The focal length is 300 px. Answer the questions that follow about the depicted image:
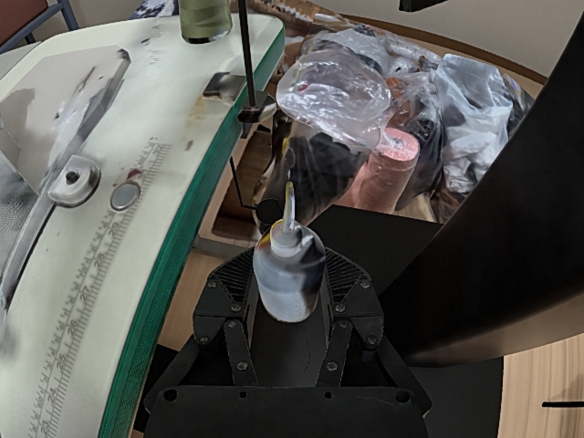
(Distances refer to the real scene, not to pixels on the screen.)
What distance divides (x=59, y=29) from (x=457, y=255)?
6.519 ft

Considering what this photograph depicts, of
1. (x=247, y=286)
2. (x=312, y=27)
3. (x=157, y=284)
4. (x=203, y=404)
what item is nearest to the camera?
(x=203, y=404)

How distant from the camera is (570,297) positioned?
0.123m

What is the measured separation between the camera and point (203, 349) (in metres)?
0.112

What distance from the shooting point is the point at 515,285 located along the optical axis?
173 mm

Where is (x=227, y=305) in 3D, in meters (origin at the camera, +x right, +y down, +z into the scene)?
(-0.030, 0.041, 0.136)

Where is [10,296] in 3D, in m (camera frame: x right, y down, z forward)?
(-0.221, 0.060, 0.159)

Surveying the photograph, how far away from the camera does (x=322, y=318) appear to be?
22.76 inches

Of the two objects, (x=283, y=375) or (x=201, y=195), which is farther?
(x=283, y=375)

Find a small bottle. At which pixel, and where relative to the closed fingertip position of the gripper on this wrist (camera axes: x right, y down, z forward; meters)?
[279, 252], offset (-0.004, -0.013, -0.058)

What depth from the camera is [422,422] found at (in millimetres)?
64

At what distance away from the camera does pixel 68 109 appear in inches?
9.49

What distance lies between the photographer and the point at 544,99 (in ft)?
0.498

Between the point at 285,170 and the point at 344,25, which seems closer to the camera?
the point at 285,170

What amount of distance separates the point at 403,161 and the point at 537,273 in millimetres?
569

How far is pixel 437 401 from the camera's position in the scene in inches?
18.97

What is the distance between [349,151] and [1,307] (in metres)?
0.391

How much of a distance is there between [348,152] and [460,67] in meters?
0.517
